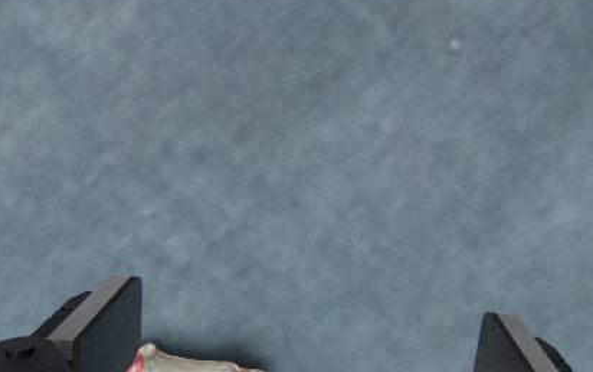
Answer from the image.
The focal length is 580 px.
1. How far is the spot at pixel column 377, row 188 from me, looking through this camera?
About 24.1cm from the camera.
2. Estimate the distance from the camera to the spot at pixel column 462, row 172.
I'd estimate 23.8cm.
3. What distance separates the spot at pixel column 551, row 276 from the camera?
Depth: 24.7cm.
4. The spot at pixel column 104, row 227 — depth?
It's 25.0cm away.
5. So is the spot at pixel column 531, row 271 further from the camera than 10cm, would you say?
yes
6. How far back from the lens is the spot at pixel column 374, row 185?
I'd estimate 24.1cm.
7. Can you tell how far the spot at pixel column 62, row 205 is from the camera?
24.9cm.
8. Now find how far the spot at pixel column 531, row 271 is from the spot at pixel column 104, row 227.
It's about 18.5cm.
